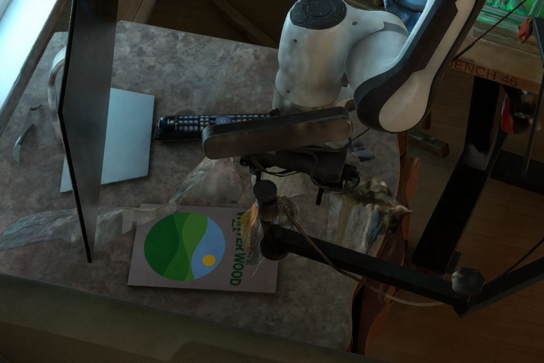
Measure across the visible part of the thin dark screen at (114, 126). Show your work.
Actual size: about 16.2 cm
Opposite edges: (56, 134), (152, 122)
Apparent size = sqrt((152 - 56)^2 + (134 - 122)^2) = 97 px
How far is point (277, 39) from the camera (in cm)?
283.1
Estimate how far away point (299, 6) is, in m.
1.49
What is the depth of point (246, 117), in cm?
196.7
